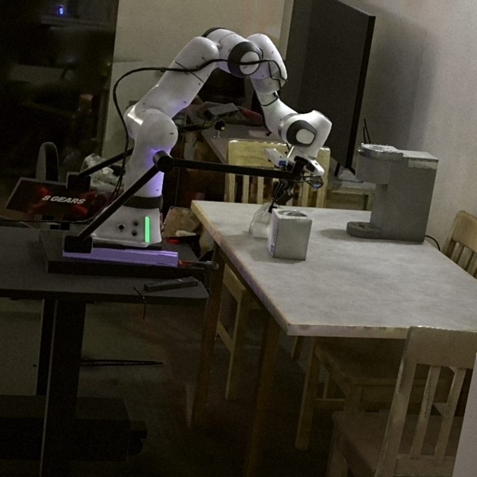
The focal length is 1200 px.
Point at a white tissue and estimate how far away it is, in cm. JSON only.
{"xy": [259, 220], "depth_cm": 391.4}
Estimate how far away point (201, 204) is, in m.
4.221
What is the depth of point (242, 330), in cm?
441.5
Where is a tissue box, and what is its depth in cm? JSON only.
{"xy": [289, 239], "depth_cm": 368.6}
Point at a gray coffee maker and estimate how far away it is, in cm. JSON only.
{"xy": [415, 177], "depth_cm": 403.1}
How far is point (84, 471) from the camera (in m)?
3.816
